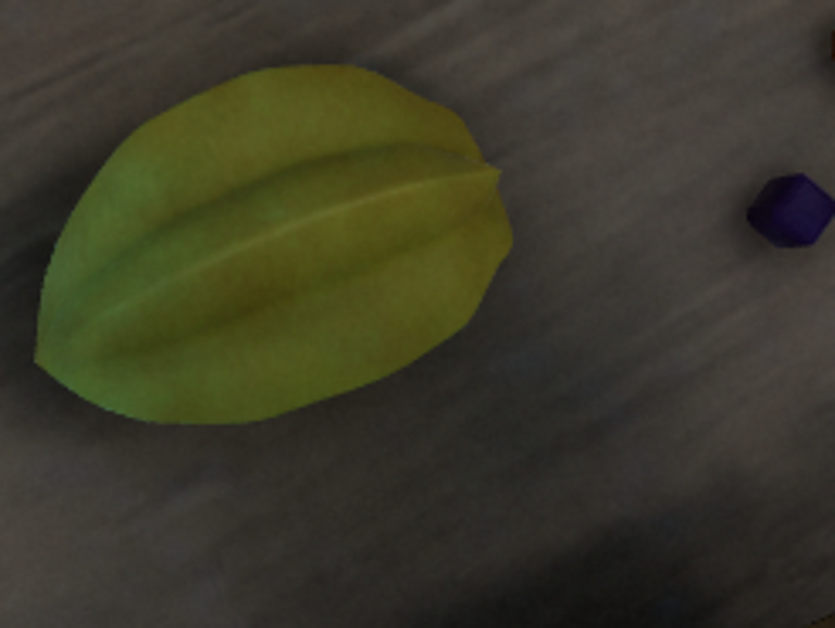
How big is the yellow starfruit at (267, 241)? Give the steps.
Real span ≈ 9.1 cm
Edges: (37, 322), (488, 165)
Apparent span = √((488 - 37)² + (322 - 165)²) = 478 px
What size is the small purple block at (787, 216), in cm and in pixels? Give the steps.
Real span ≈ 1.7 cm
Edges: (768, 240), (814, 183)
Apparent span = √((814 - 768)² + (240 - 183)²) = 73 px
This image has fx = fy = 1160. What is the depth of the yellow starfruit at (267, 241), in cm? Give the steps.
Depth = focal length × real span / apparent span = 1160 × 9.1 / 478 = 22.1 cm
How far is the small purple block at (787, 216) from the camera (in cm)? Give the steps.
Depth = focal length × real span / apparent span = 1160 × 1.7 / 73 = 27.0 cm
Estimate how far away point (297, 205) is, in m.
0.206
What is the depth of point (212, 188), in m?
0.217
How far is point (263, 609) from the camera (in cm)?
26.0
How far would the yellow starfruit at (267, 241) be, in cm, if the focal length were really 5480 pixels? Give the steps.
Depth = focal length × real span / apparent span = 5480 × 9.1 / 478 = 104.3 cm
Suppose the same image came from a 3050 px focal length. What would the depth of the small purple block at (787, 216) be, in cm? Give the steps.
Depth = focal length × real span / apparent span = 3050 × 1.7 / 73 = 71.0 cm
